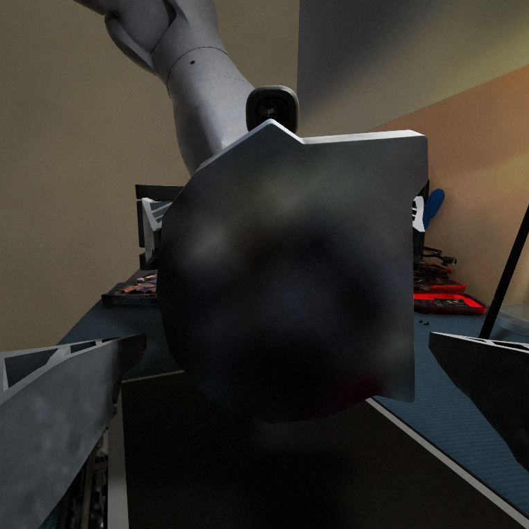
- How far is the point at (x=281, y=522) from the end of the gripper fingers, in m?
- about 0.132 m
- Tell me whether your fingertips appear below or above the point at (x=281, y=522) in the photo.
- above
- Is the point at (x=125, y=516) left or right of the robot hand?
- left
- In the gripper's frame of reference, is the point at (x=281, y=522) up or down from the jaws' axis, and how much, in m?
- 0.118 m down
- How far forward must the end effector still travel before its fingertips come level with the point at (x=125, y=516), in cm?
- about 6.2 cm
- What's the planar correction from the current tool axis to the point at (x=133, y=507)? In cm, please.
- 7.3 cm left and 11.8 cm down
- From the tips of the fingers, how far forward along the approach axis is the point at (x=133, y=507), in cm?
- about 6.8 cm
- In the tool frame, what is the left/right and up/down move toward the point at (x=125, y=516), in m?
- 0.075 m left and 0.118 m down
